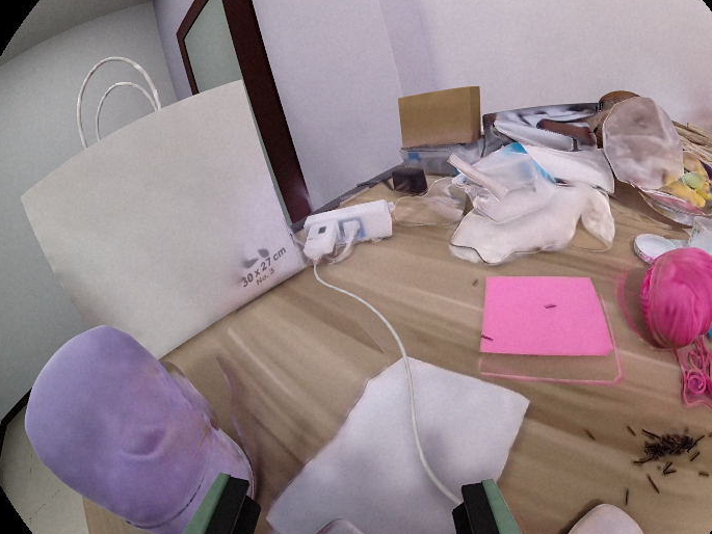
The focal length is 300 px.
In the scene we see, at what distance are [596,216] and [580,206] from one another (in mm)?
26

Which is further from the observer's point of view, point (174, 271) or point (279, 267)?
point (279, 267)

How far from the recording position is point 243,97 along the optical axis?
29.7 centimetres

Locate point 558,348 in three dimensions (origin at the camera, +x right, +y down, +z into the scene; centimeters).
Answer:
(16.3, 6.6, 19.2)

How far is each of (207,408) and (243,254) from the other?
232 millimetres

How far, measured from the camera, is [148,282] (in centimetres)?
29.3

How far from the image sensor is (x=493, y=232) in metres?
0.333

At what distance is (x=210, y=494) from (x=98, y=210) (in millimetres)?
317

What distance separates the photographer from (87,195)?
0.729ft

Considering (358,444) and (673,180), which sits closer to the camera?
(358,444)

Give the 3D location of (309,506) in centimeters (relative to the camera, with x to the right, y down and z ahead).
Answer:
(-3.2, 15.3, 14.4)

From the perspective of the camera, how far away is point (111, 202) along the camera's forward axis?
9.56 inches

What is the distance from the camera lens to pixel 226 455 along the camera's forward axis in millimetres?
148

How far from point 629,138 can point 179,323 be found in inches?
28.03

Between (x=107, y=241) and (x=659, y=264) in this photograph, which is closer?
(x=659, y=264)

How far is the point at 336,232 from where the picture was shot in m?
0.414

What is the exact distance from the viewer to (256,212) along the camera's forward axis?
0.354 m
